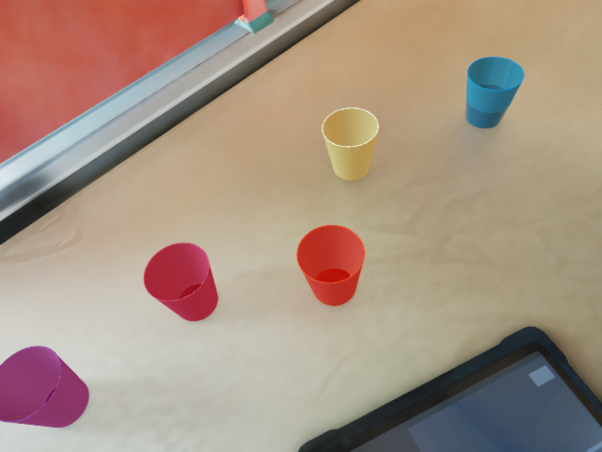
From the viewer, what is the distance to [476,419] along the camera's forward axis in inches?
18.62

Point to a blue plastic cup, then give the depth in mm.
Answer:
[495,98], 664 mm

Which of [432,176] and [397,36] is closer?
[432,176]

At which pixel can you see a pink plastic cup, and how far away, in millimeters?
(184, 279), 608 millimeters

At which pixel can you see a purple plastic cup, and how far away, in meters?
(53, 395), 0.468 meters

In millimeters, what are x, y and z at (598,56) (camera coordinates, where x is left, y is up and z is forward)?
(-517, 295, 793)

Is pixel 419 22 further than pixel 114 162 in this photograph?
Yes

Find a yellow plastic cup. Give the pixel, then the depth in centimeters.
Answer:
(346, 141), 70.9 centimeters

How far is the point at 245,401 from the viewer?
525mm

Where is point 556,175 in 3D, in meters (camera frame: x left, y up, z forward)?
(-0.368, 0.073, 0.658)

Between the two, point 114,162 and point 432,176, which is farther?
point 114,162

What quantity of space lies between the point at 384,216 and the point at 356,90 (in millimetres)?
279

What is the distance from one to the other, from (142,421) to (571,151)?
69.3cm

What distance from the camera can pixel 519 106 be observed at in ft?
2.44

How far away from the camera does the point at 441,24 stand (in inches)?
35.29

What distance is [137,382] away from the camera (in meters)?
0.55

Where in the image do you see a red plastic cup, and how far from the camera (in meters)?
(324, 263), 0.602 meters

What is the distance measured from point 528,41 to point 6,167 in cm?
92.5

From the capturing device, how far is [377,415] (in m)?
0.48

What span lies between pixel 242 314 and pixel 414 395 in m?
0.23

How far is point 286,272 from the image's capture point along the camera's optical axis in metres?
0.62

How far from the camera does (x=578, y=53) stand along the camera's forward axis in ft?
2.64
